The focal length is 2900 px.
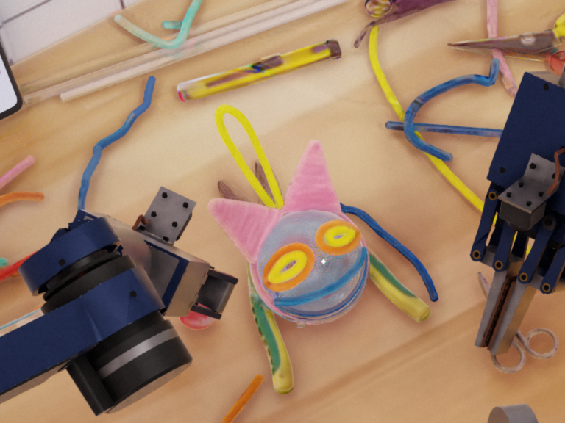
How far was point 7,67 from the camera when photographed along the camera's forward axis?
223.7 centimetres

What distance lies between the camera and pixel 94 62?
7.454ft

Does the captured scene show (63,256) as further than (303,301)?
No

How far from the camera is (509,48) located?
2221mm

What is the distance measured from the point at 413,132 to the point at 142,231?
317 millimetres

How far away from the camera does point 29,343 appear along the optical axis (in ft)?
5.503

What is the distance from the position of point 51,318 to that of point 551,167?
17.58 inches

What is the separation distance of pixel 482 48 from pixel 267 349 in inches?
12.36

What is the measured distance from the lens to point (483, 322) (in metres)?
2.032

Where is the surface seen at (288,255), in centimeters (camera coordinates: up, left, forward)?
(-3.1, -0.4, 204.7)

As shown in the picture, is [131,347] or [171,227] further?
[171,227]

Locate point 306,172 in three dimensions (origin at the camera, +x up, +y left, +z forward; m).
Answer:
(0.028, -0.017, 2.065)

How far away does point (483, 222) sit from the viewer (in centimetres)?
202.3

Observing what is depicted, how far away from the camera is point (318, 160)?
206.6 centimetres

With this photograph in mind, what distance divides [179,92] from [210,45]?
5.1 centimetres

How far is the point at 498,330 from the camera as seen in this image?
2.027 metres

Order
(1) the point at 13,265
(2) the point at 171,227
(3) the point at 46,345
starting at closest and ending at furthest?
(3) the point at 46,345 → (2) the point at 171,227 → (1) the point at 13,265
